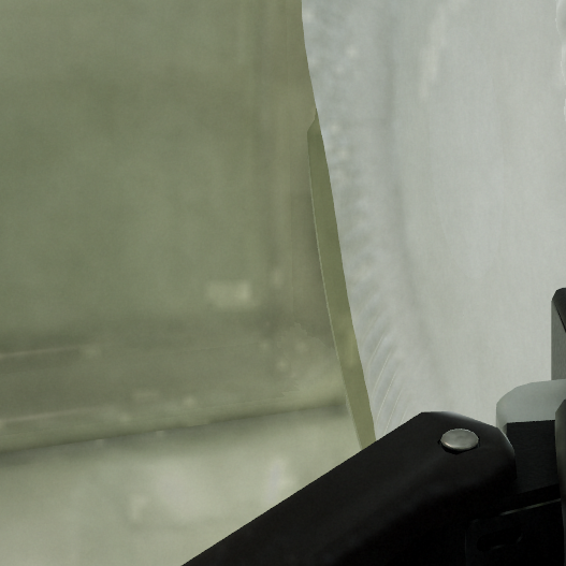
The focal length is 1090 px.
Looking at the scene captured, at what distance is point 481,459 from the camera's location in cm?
11.5

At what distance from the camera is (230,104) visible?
1.422 feet

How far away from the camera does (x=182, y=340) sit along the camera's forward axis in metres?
0.463

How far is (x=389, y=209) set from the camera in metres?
0.338

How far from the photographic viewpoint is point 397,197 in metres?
0.334

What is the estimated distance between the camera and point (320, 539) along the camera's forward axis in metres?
0.103

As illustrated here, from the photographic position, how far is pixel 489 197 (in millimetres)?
244

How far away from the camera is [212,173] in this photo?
1.452 feet

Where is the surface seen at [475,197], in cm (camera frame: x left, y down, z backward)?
(-4.6, -2.0, -25.5)

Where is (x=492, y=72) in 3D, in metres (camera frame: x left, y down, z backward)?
(-0.045, -0.046, -0.233)

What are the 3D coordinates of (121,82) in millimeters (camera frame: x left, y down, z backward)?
(61, -76, -421)

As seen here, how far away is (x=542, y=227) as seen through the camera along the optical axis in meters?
0.212
